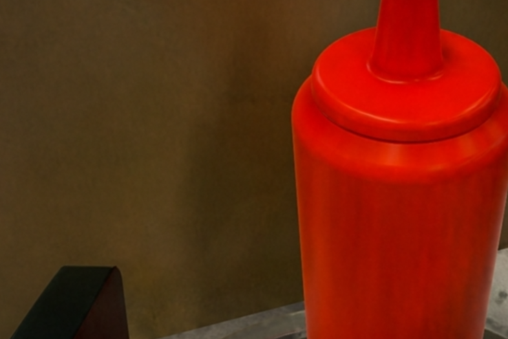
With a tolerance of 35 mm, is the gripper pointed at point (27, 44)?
no
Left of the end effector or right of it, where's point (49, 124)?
Left, I think.
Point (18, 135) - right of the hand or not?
no
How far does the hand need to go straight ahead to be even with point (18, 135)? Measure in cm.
Estimated 6.2 cm.
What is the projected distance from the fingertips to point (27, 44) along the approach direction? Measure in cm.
Roughly 5.8 cm.
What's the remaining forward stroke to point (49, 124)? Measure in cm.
Still 6.4 cm.
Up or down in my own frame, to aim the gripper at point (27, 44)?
It's up in the gripper's frame.
